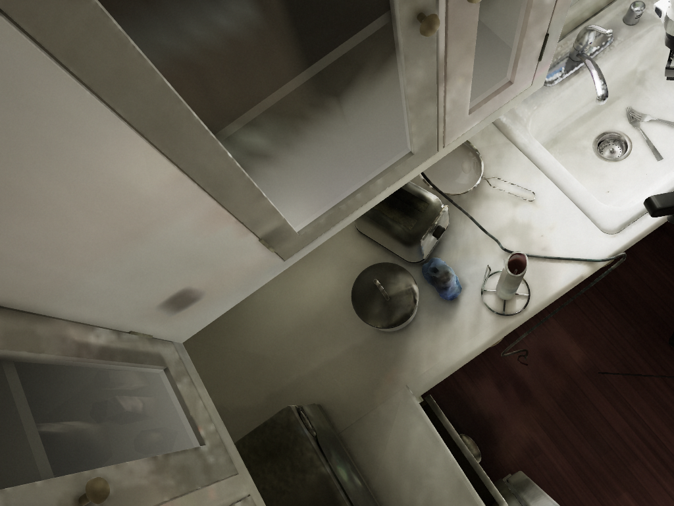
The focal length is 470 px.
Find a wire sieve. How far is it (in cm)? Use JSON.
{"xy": [457, 182], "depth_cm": 137.8}
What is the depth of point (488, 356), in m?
2.084
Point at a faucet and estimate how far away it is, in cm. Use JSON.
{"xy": [586, 38], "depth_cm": 130.1}
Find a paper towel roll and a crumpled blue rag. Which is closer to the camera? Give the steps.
Paper towel roll: at (506, 286), depth ≈ 111.5 cm
Crumpled blue rag: at (447, 276), depth ≈ 124.3 cm
Depths: 111.5 < 124.3
Answer: paper towel roll
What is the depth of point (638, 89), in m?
1.546
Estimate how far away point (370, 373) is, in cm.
128.0
